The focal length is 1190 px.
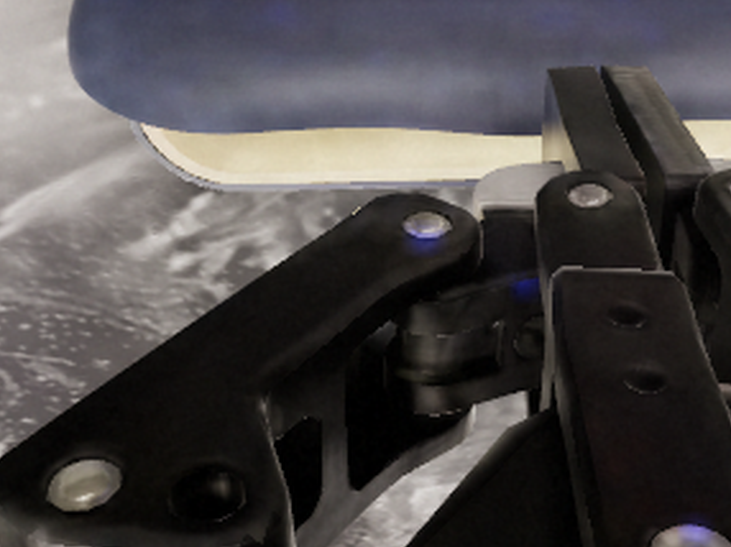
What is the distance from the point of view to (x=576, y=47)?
191 mm

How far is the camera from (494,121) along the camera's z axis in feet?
0.62

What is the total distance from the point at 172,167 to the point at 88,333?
86 mm

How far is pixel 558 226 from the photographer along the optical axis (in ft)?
0.40

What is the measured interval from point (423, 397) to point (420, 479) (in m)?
0.28

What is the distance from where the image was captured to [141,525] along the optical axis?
88 mm

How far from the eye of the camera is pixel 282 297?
0.11 metres

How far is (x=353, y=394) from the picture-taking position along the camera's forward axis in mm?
129

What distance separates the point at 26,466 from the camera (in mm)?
94

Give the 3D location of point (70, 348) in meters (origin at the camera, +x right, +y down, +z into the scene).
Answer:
(-0.086, 0.022, 0.351)

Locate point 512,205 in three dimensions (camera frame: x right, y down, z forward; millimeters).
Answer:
(17, -8, 139)

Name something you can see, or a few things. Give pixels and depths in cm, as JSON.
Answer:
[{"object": "open glasses case", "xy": [448, 37], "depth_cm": 19.2}]

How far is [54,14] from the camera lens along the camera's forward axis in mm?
269
